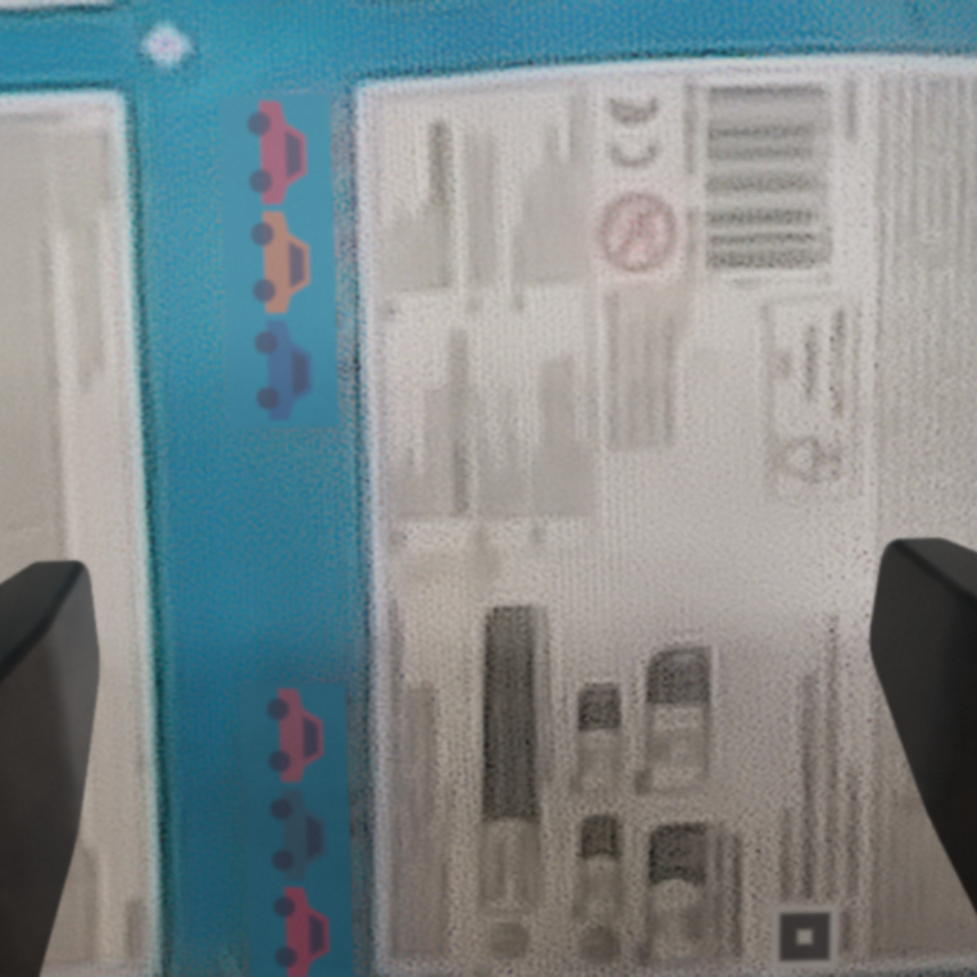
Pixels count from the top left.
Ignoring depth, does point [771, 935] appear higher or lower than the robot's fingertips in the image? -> In the image, point [771, 935] appears lower than the robot's fingertips.
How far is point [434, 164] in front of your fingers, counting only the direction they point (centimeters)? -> Estimated 10.1 centimeters.
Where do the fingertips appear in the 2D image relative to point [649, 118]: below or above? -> In the 2D image, the fingertips are below point [649, 118].
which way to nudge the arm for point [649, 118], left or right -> right
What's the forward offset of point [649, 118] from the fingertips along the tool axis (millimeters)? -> Something like 101 millimeters.
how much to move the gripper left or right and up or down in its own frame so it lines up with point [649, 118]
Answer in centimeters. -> It's 3.2 centimeters to the right and 1.9 centimeters up in the gripper's frame.
